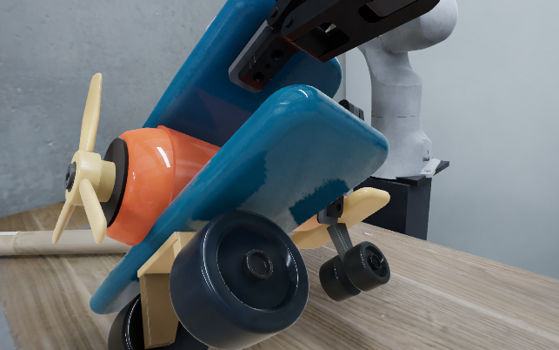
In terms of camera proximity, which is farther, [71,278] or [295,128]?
[71,278]

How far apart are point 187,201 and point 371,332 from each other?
250 mm

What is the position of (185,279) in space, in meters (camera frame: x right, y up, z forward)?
(-0.039, -0.043, 0.132)

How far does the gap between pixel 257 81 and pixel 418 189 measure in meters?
0.69

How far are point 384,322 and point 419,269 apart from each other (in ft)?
0.38

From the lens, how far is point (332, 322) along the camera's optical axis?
329 mm

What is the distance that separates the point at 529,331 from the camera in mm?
306

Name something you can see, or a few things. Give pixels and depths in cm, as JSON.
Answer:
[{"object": "toy airplane", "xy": [240, 150], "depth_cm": 13.3}]

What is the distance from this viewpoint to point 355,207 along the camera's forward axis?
0.963 feet

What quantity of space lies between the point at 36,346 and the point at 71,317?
0.138ft

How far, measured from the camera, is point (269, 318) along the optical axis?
13.1cm

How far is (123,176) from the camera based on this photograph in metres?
0.17

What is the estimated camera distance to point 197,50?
0.584 feet

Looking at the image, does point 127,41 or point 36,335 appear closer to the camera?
point 36,335

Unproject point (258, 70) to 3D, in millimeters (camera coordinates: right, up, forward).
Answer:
(-11, 55, 172)

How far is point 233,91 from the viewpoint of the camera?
19.9cm

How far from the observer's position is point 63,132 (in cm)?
73.6

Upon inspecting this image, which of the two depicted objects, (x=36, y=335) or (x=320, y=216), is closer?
(x=320, y=216)
